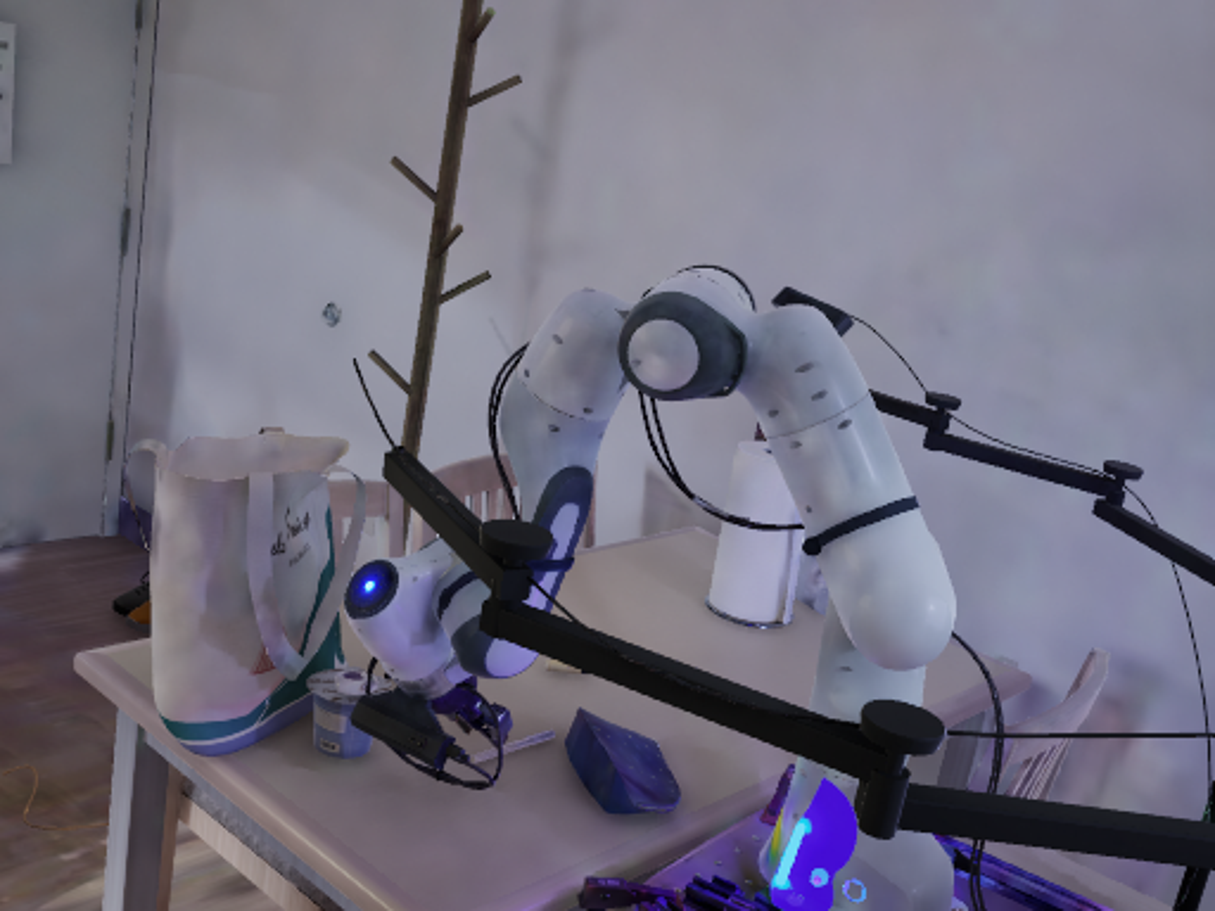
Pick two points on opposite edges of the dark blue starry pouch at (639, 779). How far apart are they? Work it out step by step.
Actual span: about 16.4 cm
Edge pixels: (567, 748), (680, 796)
Span in the image = sqrt((680 - 567)^2 + (796 - 748)^2) = 123 px
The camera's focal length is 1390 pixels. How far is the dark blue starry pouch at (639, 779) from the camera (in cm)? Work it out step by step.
Distance from the camera = focal length * actual span / span in the image = 1390 * 16.4 / 123 = 185.3 cm
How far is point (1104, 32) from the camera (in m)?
2.19
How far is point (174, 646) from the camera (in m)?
1.65
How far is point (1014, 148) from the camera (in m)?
2.31
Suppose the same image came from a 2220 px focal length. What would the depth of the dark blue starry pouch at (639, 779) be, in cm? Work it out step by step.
Distance from the camera = focal length * actual span / span in the image = 2220 * 16.4 / 123 = 296.0 cm
